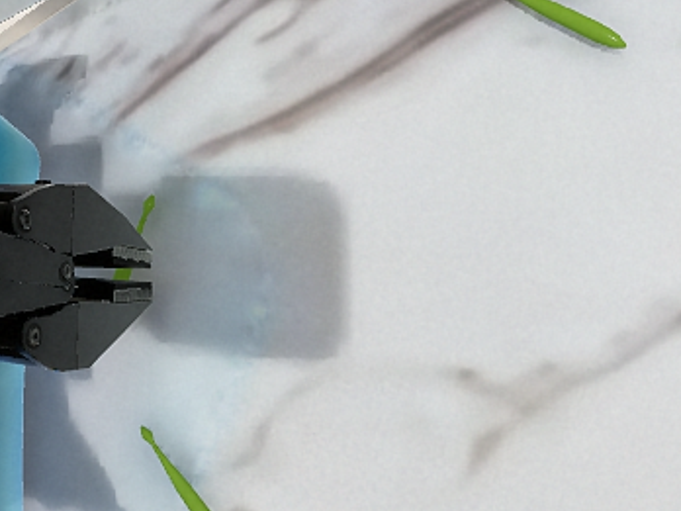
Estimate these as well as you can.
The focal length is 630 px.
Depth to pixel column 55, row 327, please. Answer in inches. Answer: 4.5 inches
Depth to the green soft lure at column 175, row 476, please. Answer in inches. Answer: 6.8 inches
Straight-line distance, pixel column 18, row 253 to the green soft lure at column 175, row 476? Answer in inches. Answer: 3.7 inches
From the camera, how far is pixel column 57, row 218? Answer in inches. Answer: 4.5 inches
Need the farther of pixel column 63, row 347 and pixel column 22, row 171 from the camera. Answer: pixel column 22, row 171
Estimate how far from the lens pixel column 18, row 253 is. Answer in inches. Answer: 4.1 inches
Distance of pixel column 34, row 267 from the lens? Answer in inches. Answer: 4.3 inches
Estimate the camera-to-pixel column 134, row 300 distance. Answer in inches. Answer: 6.3 inches
